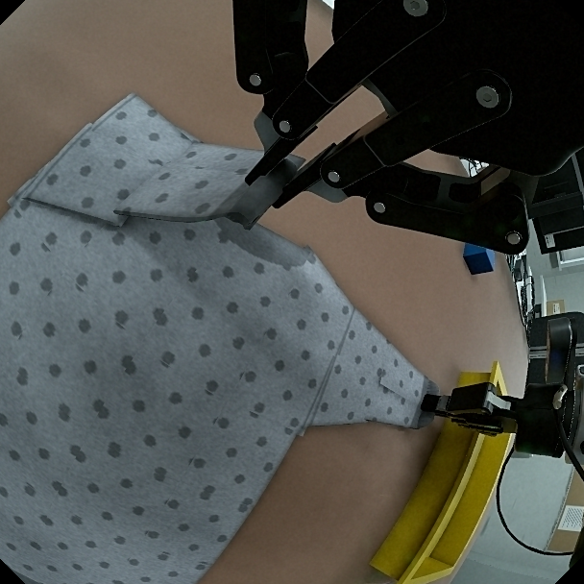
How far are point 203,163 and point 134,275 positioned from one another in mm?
86

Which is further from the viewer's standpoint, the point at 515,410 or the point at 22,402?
the point at 515,410

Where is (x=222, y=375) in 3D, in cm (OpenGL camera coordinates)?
(-4.8, -5.7, -17.8)

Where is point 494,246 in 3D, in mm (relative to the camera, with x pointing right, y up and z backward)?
(67, 15, -71)

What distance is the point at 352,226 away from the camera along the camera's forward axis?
10.79 inches

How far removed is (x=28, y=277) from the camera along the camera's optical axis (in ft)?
0.37

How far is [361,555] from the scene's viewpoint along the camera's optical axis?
0.764ft

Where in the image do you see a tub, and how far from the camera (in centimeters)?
[431,523], 23.7 centimeters

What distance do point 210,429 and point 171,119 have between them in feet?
0.80

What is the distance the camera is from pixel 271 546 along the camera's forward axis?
0.578 feet

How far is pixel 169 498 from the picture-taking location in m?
0.14

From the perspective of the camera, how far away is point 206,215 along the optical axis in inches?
4.78

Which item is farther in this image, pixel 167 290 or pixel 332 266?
pixel 332 266

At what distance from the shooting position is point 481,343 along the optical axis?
46.3 cm

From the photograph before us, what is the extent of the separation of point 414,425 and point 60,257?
376mm

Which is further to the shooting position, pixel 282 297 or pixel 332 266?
pixel 332 266

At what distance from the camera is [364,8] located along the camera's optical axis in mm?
37

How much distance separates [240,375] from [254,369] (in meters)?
0.01
